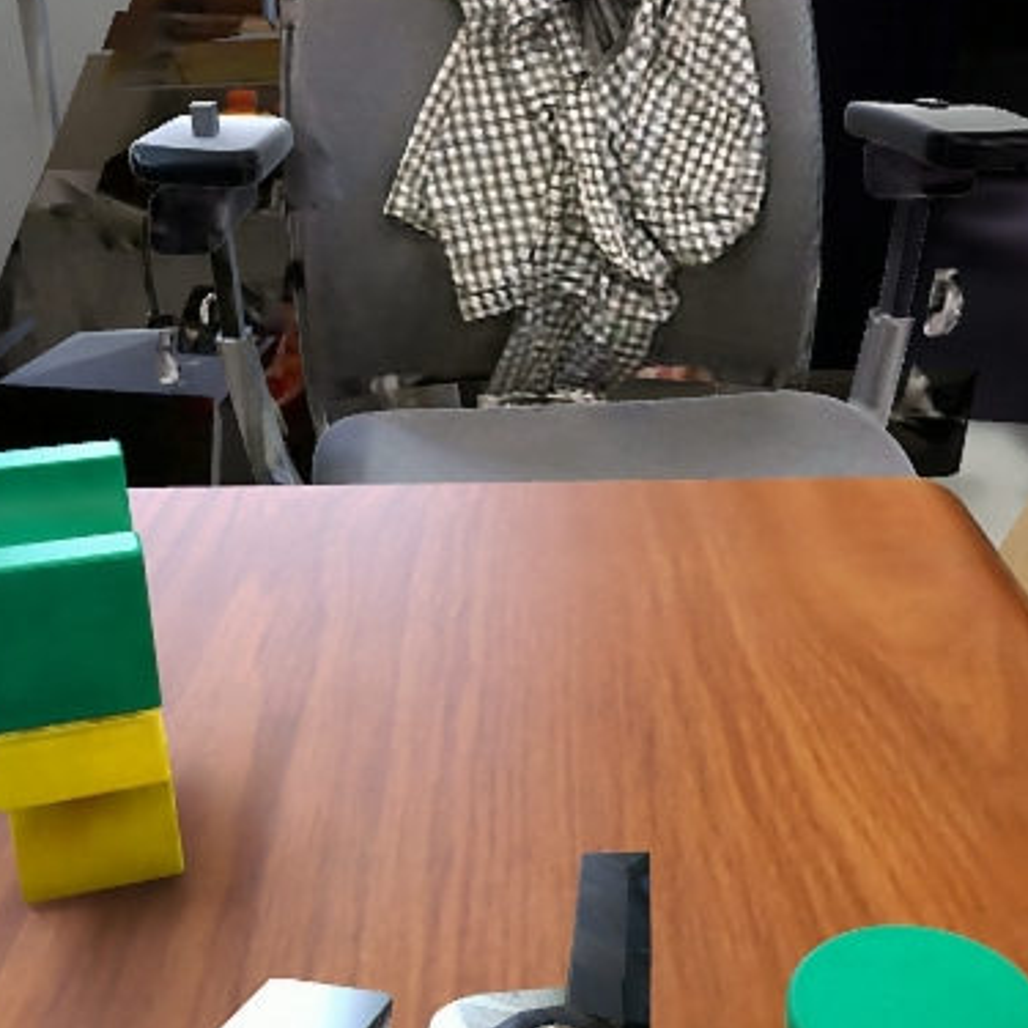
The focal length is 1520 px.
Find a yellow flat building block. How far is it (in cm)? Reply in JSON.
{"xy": [113, 766], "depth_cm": 26.2}
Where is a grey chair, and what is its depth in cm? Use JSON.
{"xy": [524, 121], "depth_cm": 133.3}
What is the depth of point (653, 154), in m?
1.36
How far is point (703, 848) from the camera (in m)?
0.30
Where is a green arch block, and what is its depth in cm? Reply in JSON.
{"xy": [69, 563], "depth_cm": 24.6}
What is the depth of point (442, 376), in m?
1.41
